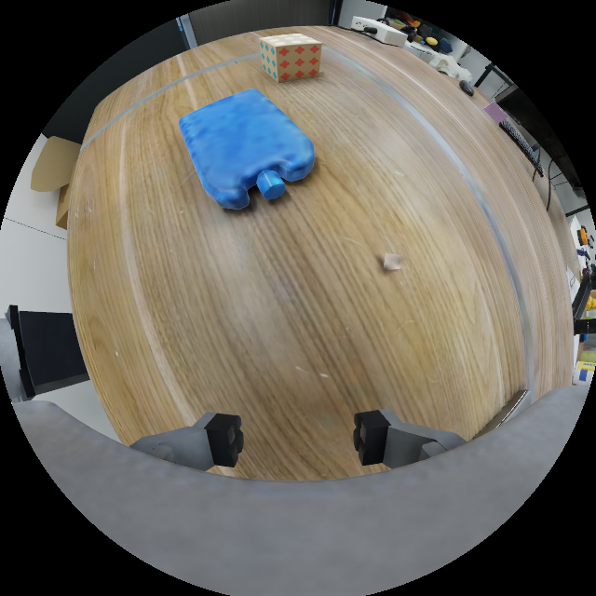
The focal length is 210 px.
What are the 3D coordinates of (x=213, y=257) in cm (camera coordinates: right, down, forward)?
(-6.1, -2.9, 14.2)

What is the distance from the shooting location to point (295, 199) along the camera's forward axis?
147mm

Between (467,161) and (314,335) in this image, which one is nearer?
(314,335)

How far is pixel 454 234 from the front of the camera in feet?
0.491

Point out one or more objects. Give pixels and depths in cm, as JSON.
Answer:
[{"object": "patterned cube", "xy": [301, 63], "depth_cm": 13.6}, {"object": "flat blue container", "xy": [248, 142], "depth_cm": 12.7}]

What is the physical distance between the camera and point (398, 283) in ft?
0.473

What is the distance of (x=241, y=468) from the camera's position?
129mm

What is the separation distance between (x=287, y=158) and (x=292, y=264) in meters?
0.078

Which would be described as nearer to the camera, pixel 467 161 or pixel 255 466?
pixel 255 466

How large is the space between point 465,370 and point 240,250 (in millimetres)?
216

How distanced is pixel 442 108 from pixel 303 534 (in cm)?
41.6

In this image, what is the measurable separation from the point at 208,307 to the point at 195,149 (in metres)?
0.129

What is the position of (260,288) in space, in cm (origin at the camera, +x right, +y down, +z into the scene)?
(-2.6, -0.7, 14.1)

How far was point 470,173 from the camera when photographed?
158 mm

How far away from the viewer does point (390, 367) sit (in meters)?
0.139

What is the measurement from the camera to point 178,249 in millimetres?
141

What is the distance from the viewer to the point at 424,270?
0.146 meters
